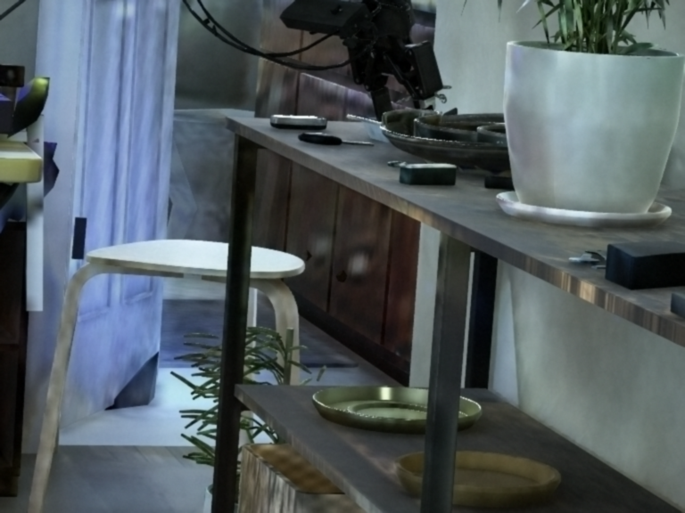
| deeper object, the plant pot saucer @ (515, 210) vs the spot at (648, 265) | The plant pot saucer @ (515, 210). |
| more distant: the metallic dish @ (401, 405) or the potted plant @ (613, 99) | The metallic dish. |
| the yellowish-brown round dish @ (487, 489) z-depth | 286 centimeters. |
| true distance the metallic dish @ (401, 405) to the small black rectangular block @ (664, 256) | 119 centimeters. |
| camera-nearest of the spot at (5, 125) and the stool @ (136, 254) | The spot at (5, 125). |
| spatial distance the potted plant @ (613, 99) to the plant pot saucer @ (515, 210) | 14 centimeters. |
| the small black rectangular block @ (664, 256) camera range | 221 centimeters. |
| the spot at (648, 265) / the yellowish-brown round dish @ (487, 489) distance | 71 centimeters. |
